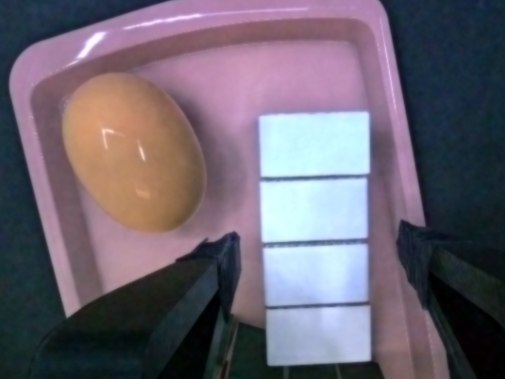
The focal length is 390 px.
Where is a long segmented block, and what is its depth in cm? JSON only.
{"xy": [305, 342], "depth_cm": 13.7}
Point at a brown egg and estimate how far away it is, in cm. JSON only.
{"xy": [159, 175], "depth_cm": 12.7}
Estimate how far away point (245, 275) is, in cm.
17.1
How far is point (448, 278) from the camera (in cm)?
10.8
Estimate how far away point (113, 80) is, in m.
0.130
